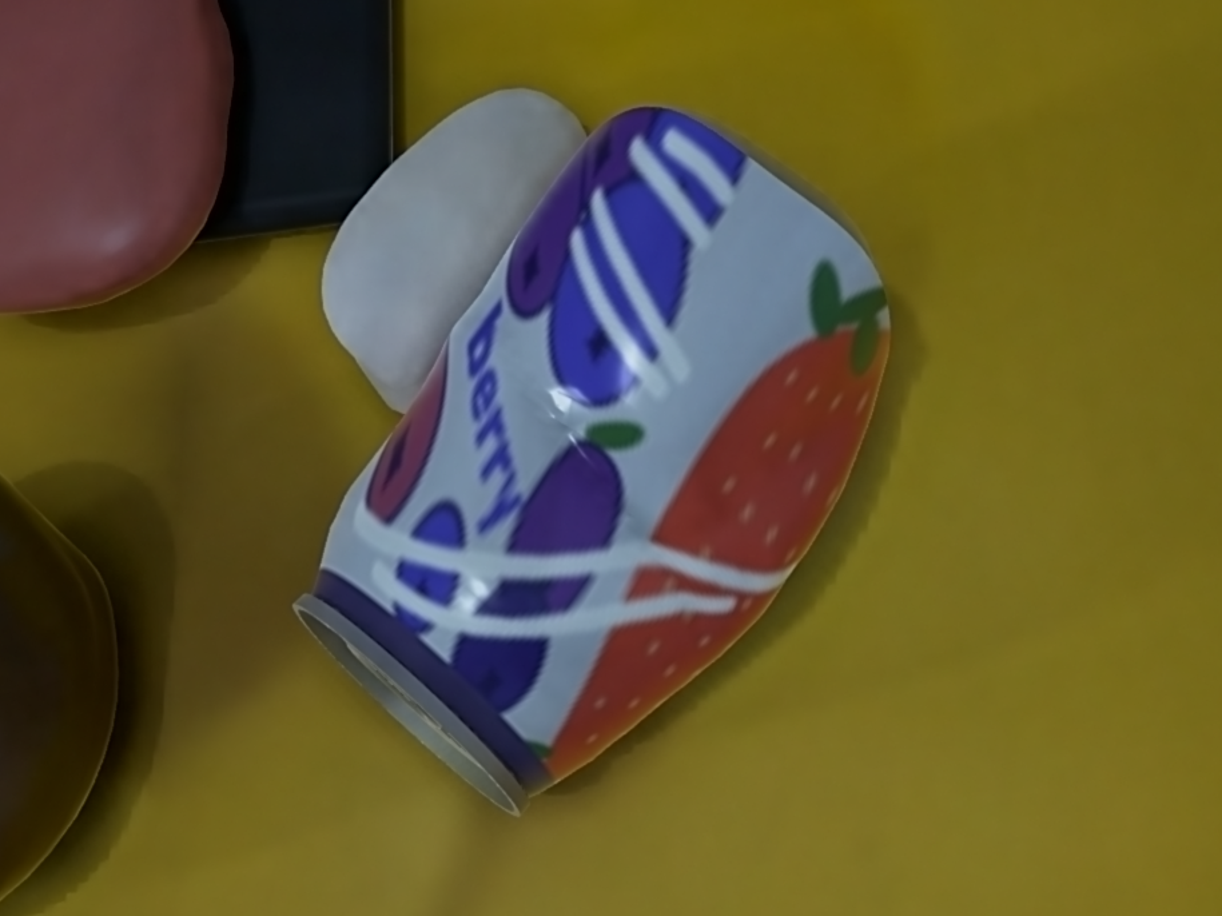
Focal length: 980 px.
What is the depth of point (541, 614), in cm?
15.1
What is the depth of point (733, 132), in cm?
16.1
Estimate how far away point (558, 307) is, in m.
0.157
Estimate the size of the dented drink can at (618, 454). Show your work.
True size ≈ 11.6 cm
Edge pixels: (422, 742), (806, 181)
Size in the image = √((806 − 422)² + (742 − 181)²) = 680 px
